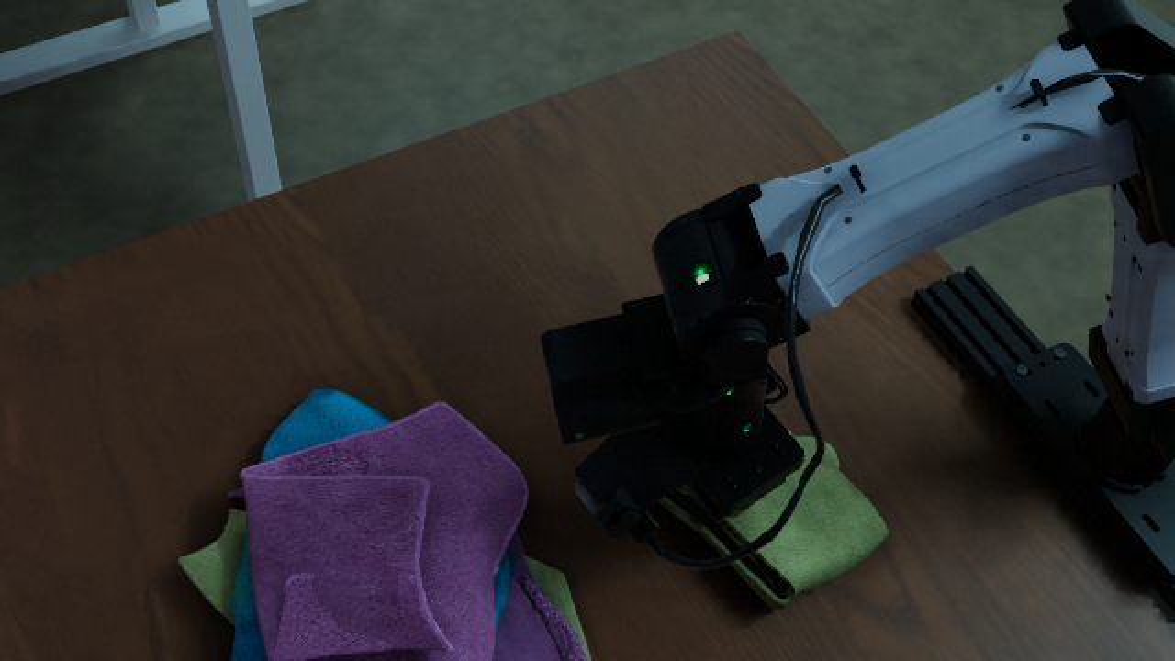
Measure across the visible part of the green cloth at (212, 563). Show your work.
True span: about 4.2 cm
Opposite edges: (178, 559), (238, 567)
Apparent span = sqrt((238 - 178)^2 + (567 - 559)^2) = 61 px
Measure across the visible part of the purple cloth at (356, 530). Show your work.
True span: about 17.9 cm
Opposite edges: (248, 530), (515, 530)
Apparent span = 515 - 248 = 267 px
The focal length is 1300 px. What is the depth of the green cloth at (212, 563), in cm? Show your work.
Depth = focal length * true span / apparent span = 1300 * 4.2 / 61 = 89.5 cm
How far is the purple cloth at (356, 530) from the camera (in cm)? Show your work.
Depth = focal length * true span / apparent span = 1300 * 17.9 / 267 = 87.2 cm
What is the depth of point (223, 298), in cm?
104.8
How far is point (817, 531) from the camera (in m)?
0.92
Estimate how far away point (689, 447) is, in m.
0.81
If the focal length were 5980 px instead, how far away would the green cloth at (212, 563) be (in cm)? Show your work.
Depth = focal length * true span / apparent span = 5980 * 4.2 / 61 = 411.7 cm
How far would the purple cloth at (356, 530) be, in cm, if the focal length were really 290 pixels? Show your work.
Depth = focal length * true span / apparent span = 290 * 17.9 / 267 = 19.4 cm
